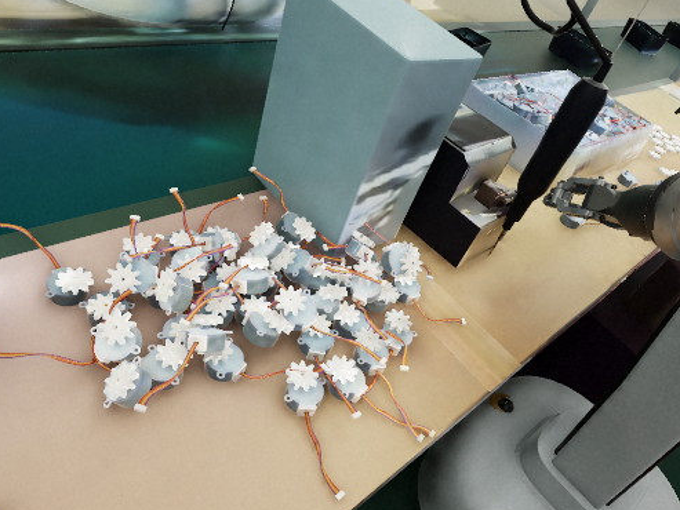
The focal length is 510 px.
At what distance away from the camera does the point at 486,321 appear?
0.668 meters

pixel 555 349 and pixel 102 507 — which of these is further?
pixel 555 349

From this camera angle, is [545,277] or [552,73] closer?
[545,277]

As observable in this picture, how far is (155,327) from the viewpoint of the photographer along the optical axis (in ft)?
1.690

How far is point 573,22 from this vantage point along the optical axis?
590mm

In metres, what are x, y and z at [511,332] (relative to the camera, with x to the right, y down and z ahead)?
(0.227, 0.105, 0.667)

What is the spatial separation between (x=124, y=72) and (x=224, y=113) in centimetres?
17.7

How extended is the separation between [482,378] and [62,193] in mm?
550

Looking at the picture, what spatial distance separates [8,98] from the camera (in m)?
0.723

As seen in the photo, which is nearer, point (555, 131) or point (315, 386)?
point (315, 386)

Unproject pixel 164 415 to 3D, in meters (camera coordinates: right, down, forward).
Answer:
(-0.159, 0.147, 0.449)

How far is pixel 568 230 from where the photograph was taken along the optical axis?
0.908 meters

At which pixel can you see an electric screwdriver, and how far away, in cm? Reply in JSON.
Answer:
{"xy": [593, 91], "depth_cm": 58.5}

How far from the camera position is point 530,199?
672mm

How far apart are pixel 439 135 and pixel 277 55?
220 millimetres

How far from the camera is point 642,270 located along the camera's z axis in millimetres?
1601

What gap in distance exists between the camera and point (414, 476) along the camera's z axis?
4.233ft

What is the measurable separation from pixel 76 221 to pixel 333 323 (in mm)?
319

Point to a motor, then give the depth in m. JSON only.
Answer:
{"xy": [64, 288], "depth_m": 0.483}
